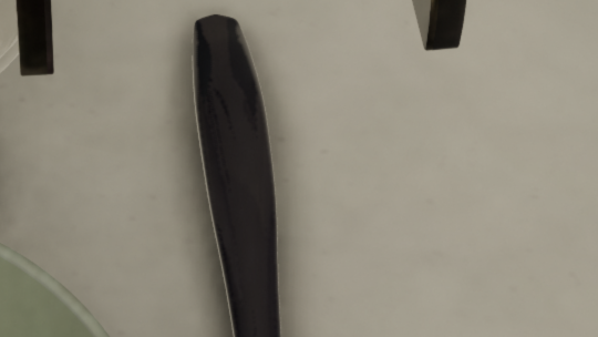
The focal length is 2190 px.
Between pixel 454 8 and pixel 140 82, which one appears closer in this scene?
pixel 454 8

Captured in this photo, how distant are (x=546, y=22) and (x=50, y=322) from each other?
8.24 inches

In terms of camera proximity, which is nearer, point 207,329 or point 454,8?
point 454,8

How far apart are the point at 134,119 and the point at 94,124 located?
0.035 feet

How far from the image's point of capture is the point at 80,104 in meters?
0.581

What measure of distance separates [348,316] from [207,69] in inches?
3.18

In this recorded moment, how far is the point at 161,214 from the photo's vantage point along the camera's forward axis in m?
0.557

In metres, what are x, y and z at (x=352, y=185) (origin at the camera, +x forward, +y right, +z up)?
(0.567, 0.014, -0.004)

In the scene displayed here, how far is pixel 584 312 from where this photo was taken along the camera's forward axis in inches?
21.41

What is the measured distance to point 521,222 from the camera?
1.843ft

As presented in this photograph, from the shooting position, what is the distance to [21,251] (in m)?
0.547

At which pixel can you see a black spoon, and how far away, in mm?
[230,140], 554 mm

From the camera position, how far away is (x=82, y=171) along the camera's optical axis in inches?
22.26

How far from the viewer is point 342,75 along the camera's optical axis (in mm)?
592

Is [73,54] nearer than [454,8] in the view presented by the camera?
No

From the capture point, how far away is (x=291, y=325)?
537 millimetres

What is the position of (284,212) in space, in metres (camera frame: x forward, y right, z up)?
(0.560, -0.004, -0.011)

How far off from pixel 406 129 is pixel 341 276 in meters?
0.053
